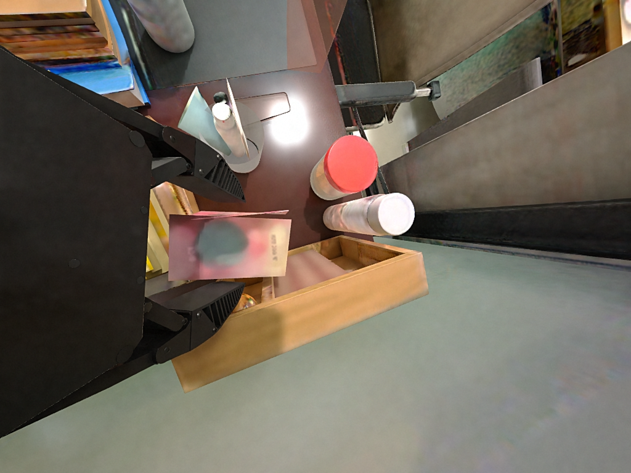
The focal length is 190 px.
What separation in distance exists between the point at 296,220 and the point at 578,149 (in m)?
0.404

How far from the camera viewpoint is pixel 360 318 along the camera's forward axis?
16.6cm

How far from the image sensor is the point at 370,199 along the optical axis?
204 millimetres

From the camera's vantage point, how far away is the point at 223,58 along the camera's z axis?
0.299 metres

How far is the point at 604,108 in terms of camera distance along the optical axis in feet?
0.754

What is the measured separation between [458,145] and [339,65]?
0.527 meters

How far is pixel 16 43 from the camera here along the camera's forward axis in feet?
0.698

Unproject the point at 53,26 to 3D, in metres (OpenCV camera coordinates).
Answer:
(-0.286, -0.229, 0.210)

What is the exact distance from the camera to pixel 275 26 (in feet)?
1.028

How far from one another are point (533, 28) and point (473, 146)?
1008 millimetres

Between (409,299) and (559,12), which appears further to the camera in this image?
(559,12)

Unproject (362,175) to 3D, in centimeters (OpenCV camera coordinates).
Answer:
(6.2, -7.9, 25.2)

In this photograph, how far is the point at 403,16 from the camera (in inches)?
22.94

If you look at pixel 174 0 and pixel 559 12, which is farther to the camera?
pixel 559 12

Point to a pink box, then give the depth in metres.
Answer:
(251, 252), 0.161 metres

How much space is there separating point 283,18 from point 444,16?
1.415 ft

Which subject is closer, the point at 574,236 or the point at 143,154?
the point at 143,154

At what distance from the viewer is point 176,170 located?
96 mm
